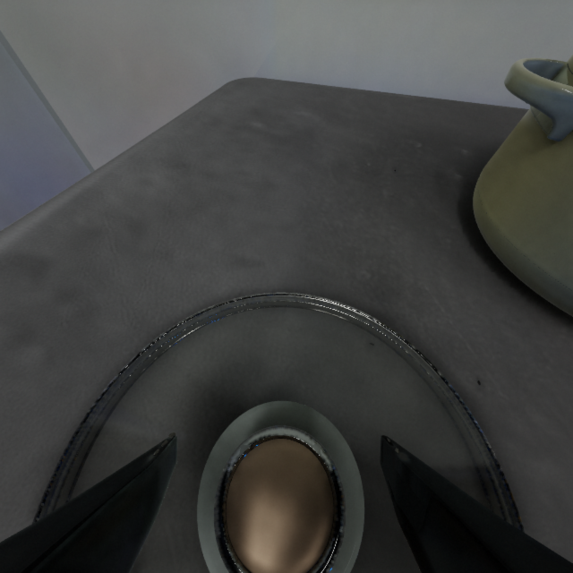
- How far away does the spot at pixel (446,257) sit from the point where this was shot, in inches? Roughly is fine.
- About 9 in
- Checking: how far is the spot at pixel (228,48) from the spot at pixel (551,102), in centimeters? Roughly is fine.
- About 59 cm
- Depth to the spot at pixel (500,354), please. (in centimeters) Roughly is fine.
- About 17 cm
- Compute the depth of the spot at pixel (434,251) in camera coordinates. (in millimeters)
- About 232 mm
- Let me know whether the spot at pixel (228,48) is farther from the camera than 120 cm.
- No
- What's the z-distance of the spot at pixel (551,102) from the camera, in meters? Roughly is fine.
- About 0.14 m
